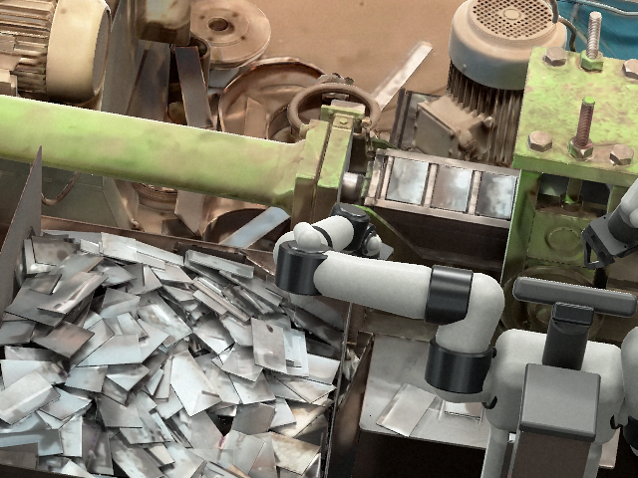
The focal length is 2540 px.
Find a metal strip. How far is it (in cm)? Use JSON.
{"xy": [187, 61], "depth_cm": 578.7}
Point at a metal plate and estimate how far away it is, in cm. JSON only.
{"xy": [251, 285], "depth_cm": 434.0}
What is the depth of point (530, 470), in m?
3.650
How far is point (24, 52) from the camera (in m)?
4.921
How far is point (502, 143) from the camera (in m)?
4.748
